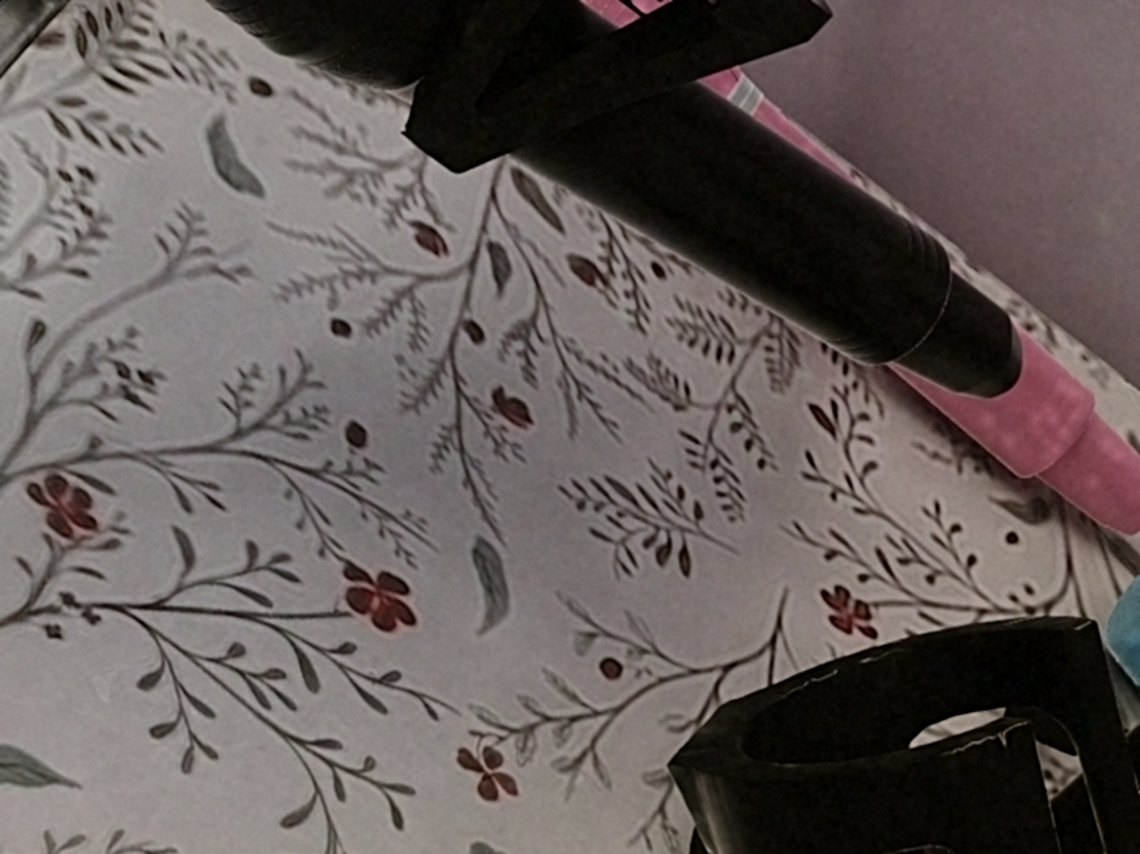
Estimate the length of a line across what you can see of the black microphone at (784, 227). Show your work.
True size ≈ 3.2 cm
Endpoints: (745, 295), (823, 163)
Apparent size = √((823 − 745)² + (295 − 163)²) = 153 px
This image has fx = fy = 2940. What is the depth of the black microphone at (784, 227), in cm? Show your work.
Distance from the camera = focal length × true size / apparent size = 2940 × 3.2 / 153 = 61.5 cm
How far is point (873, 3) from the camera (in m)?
0.976
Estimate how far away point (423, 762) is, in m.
0.601
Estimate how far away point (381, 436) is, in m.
0.671
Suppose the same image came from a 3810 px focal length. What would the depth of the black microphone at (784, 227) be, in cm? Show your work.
Distance from the camera = focal length × true size / apparent size = 3810 × 3.2 / 153 = 79.7 cm
